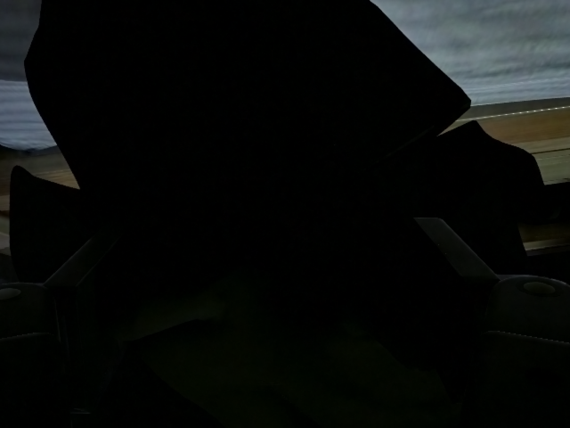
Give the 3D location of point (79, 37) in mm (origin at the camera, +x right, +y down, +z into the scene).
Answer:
(-59, -51, 156)

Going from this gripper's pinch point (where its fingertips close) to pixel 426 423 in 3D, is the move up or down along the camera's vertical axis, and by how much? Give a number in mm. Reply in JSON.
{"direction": "down", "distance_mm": 36}

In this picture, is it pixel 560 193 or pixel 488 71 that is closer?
pixel 488 71

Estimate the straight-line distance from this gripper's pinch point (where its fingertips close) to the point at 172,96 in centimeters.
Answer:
5.4

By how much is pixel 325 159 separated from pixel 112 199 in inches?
2.03

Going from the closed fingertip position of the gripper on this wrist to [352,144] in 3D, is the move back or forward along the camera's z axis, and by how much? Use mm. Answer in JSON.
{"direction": "forward", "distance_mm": 110}

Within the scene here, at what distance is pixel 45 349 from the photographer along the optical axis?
50mm

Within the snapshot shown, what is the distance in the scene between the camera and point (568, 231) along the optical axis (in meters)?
1.40

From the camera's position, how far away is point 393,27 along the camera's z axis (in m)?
0.25

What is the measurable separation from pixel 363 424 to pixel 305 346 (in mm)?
26

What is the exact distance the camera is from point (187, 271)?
0.10 m

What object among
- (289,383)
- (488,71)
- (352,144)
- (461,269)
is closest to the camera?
(461,269)

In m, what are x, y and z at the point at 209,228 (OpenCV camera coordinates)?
(-0.016, 0.003, 0.115)

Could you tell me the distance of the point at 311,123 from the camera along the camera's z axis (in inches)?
5.41

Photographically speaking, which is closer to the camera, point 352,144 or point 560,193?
point 352,144

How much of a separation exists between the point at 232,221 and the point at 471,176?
16.1 cm

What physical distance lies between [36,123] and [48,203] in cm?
24.8

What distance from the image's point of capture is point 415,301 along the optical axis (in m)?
0.10

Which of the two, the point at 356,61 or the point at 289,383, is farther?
the point at 356,61

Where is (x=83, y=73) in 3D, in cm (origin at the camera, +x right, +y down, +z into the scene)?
(-5.5, -3.8, 15.0)

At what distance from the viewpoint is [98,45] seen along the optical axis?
6.06 inches

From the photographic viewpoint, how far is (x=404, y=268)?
103mm

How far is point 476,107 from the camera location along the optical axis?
528mm

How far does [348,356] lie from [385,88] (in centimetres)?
16.2

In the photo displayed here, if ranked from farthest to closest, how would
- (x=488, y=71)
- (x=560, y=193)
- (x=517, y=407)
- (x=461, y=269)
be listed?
(x=560, y=193)
(x=488, y=71)
(x=461, y=269)
(x=517, y=407)

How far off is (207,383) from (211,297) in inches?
0.91

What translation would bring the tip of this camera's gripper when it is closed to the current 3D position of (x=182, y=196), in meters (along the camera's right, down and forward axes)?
(-0.023, -0.015, 0.005)
